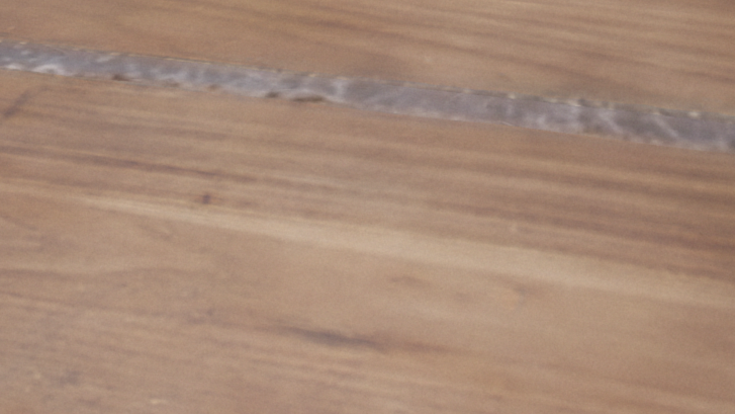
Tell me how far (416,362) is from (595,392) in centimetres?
5.0

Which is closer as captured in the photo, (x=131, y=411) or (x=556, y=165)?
(x=131, y=411)

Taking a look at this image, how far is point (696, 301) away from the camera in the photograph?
0.911 feet

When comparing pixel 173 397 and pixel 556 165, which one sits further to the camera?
pixel 556 165

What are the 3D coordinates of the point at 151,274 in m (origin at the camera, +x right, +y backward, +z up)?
(-0.068, -0.304, -0.021)

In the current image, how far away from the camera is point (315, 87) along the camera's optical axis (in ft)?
1.239

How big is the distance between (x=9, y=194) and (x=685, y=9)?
0.278 meters

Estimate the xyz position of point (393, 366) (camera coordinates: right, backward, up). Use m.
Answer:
(0.007, -0.268, -0.045)

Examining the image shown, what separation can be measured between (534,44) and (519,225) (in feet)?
0.364

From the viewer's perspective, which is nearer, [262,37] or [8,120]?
[8,120]

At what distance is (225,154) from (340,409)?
0.408 ft

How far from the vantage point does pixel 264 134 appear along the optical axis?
35.7 centimetres

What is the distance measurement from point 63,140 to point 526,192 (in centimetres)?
17.2

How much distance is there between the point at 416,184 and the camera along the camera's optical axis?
328 millimetres

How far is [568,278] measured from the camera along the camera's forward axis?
0.947ft

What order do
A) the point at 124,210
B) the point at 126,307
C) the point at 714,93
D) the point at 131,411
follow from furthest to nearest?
the point at 714,93, the point at 124,210, the point at 126,307, the point at 131,411

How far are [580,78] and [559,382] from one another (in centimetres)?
15.0

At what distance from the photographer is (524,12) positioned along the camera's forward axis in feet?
1.346

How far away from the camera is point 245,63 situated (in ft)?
1.295

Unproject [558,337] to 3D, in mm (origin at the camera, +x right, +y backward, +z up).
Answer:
(55, -271, -37)

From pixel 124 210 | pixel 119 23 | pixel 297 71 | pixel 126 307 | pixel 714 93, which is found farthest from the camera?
pixel 119 23

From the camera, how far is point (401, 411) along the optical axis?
25.6 centimetres

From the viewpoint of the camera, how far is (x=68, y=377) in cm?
27.5
